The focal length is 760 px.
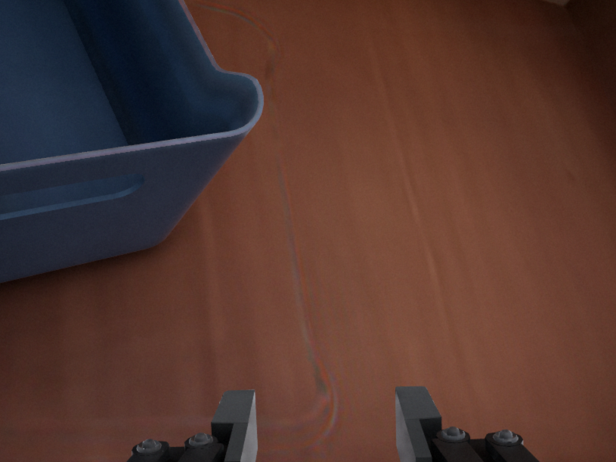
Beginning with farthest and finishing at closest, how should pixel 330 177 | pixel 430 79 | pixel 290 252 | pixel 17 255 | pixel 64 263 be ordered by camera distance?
pixel 430 79
pixel 330 177
pixel 290 252
pixel 64 263
pixel 17 255

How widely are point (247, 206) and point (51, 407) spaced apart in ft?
0.493

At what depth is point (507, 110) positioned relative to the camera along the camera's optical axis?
0.563m

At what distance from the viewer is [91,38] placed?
41.9 centimetres

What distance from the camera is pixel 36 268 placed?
0.331 metres

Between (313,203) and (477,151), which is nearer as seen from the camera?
(313,203)

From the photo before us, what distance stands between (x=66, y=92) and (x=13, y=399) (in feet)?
0.542

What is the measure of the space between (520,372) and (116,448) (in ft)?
0.768

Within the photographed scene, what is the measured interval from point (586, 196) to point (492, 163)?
0.272ft

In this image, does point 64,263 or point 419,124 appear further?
point 419,124

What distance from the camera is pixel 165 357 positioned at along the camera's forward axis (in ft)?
1.143

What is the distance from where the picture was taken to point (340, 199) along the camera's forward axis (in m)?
0.445

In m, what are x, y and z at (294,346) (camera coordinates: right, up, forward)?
(-0.007, -0.058, 0.380)

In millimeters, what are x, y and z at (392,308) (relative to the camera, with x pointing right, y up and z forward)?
(47, -43, 419)

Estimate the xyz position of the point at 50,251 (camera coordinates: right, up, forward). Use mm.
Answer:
(-108, -9, 319)

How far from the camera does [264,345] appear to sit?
1.225 ft

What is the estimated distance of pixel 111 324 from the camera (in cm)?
34.6

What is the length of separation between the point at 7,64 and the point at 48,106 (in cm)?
3.1

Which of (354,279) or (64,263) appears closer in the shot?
(64,263)

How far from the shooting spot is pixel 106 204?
29.8 cm

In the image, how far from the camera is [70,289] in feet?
1.134

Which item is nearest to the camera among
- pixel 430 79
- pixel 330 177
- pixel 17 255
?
pixel 17 255

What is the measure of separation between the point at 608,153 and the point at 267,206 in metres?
0.312
